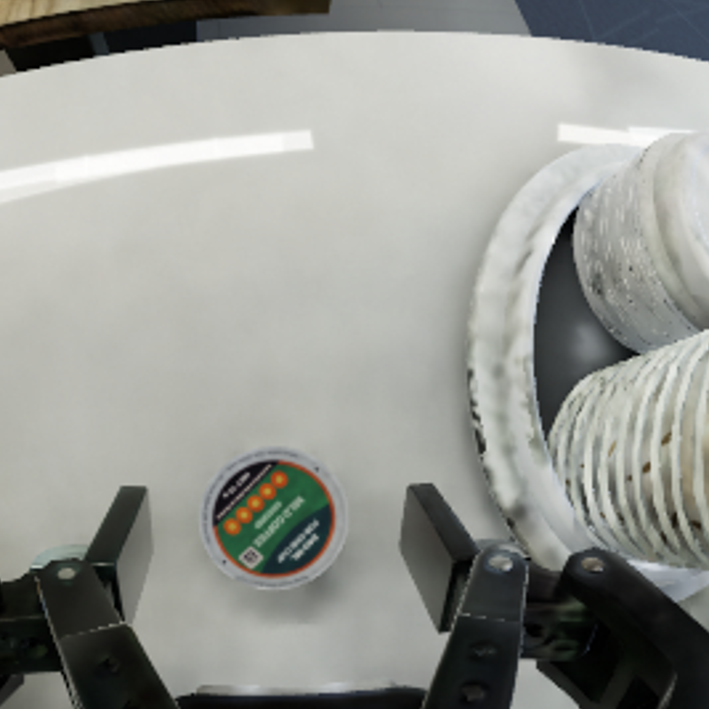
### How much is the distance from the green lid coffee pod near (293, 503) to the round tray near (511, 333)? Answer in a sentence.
I'd say 11.3 cm.

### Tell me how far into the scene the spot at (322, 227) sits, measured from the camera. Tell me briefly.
Depth: 23.6 cm.

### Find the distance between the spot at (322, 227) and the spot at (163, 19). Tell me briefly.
37.0 cm or so.

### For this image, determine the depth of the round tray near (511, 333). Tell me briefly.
Around 22.0 cm.

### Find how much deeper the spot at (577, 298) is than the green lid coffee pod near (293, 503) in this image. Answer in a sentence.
My estimate is 6.6 cm.

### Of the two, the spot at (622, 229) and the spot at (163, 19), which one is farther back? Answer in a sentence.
The farther one is the spot at (163, 19).

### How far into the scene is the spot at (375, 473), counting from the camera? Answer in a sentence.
It's about 22.6 cm away.

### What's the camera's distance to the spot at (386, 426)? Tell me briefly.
22.9 cm from the camera.

